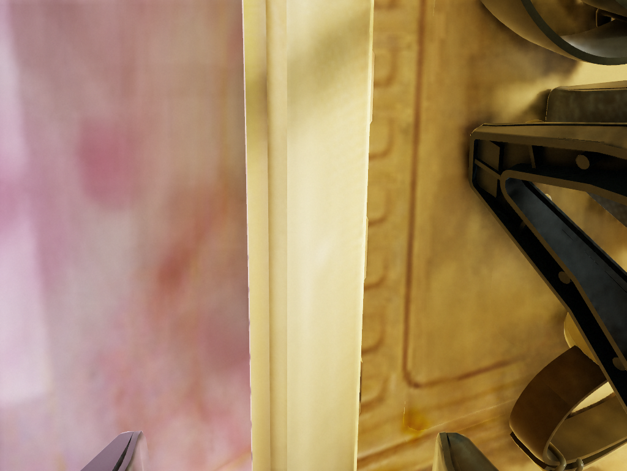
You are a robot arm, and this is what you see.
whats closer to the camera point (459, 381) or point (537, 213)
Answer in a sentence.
When point (459, 381) and point (537, 213) are compared by distance to the camera, the closer is point (537, 213).
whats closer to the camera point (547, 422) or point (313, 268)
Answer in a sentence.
When point (547, 422) and point (313, 268) are compared by distance to the camera, the closer is point (313, 268).
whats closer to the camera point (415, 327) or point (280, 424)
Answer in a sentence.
When point (415, 327) and point (280, 424) are compared by distance to the camera, the closer is point (280, 424).
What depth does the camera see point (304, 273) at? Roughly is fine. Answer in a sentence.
In camera coordinates, point (304, 273) has a depth of 6 centimeters.
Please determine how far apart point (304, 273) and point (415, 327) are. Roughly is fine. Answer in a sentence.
Measured in 3D, the distance from point (304, 273) to point (415, 327) is 10 centimeters.
